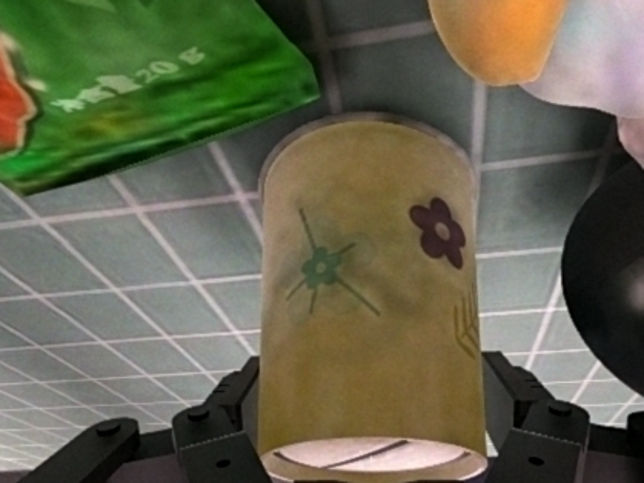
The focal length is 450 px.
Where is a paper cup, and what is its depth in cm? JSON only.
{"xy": [381, 389], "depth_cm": 8.7}
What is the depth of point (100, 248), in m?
0.179
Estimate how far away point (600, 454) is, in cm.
9.4
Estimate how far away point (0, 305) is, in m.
0.216
